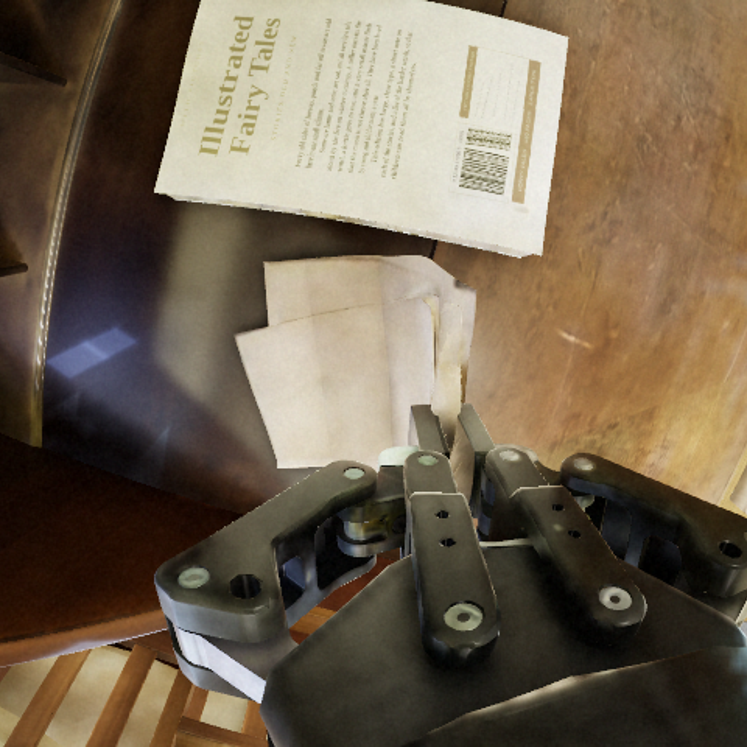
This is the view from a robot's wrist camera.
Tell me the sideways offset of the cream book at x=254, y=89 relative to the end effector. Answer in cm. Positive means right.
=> -7.9
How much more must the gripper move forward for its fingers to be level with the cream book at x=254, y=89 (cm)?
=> 11.0
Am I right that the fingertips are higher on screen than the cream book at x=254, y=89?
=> no
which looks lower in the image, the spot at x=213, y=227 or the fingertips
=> the fingertips
